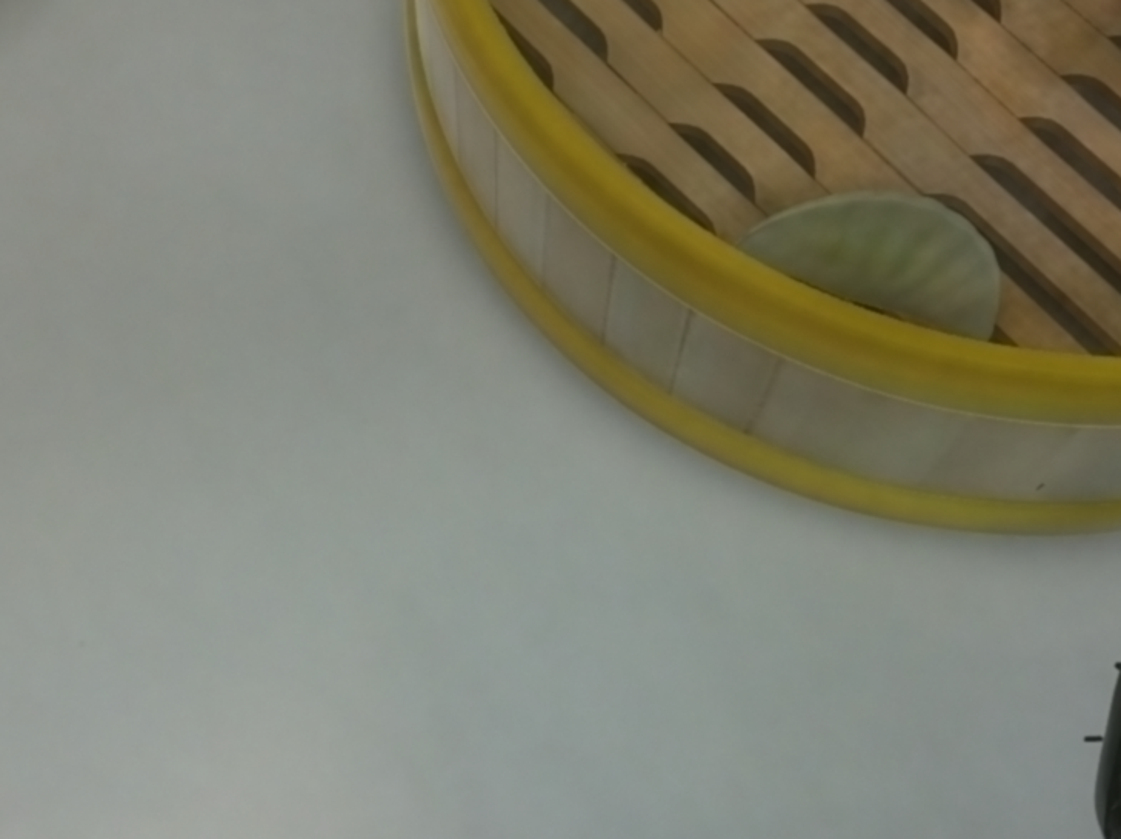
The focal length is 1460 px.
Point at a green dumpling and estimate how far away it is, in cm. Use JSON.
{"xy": [935, 251], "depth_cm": 28.1}
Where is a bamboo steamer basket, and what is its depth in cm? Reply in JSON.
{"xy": [577, 260], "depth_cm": 28.3}
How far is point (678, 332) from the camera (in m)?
0.275
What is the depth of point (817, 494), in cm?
30.4
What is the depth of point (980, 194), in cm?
30.1
